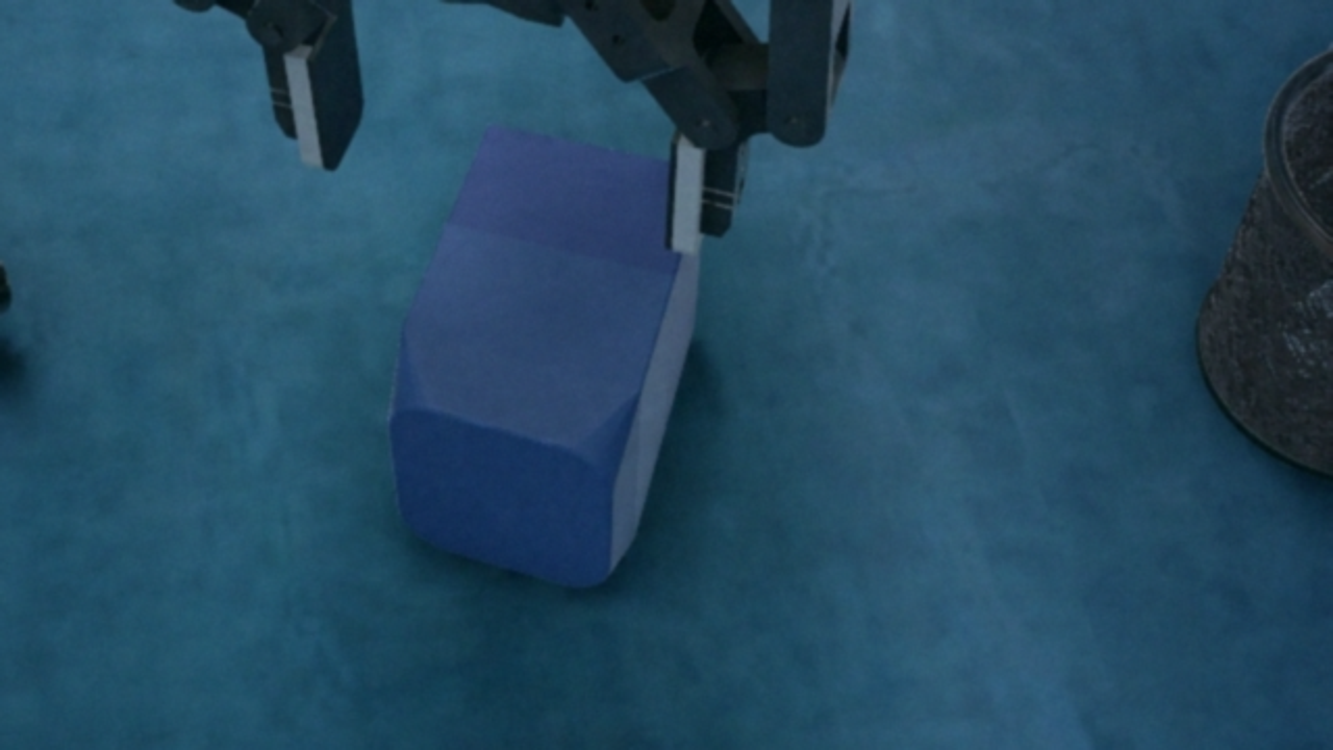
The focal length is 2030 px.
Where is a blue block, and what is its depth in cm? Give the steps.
Position in the image: (511, 388)
Endpoints: (482, 560), (599, 146)
Span in the image = sqrt((599 - 482)**2 + (560 - 146)**2) = 430 px
True span ~ 11.1 cm
Depth = focal length * true span / span in the image = 2030 * 11.1 / 430 = 52.4 cm
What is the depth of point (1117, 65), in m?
0.646
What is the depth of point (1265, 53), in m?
0.652
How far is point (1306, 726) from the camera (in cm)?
51.0
